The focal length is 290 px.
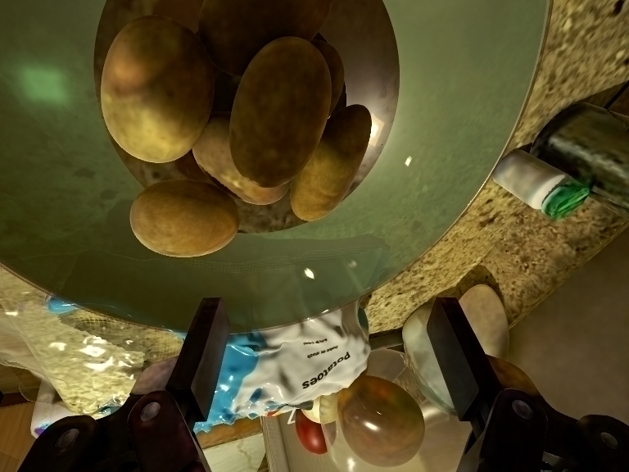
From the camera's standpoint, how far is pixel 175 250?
0.585ft

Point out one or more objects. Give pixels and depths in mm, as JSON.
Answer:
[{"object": "potato", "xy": [166, 206], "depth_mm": 167}, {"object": "white bottle", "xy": [514, 167], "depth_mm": 334}]

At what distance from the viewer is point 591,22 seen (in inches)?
10.52

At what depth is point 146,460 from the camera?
6.8 cm

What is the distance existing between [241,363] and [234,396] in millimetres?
29

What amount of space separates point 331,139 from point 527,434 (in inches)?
7.19

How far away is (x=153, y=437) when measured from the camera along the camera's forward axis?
7.1cm

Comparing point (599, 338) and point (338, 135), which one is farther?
point (599, 338)

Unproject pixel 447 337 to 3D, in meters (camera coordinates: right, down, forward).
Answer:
(0.049, 0.037, 0.105)

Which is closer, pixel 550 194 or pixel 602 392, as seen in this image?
pixel 550 194

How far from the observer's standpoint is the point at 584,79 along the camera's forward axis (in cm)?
31.1

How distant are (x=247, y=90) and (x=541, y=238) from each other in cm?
47.0

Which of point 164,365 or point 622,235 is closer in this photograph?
point 164,365

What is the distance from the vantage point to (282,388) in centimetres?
28.3

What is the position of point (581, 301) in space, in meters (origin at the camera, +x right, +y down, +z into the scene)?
(0.369, 0.091, 0.396)

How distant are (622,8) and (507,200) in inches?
8.55

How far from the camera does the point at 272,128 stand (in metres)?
0.139

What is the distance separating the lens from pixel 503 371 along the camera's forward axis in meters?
0.092
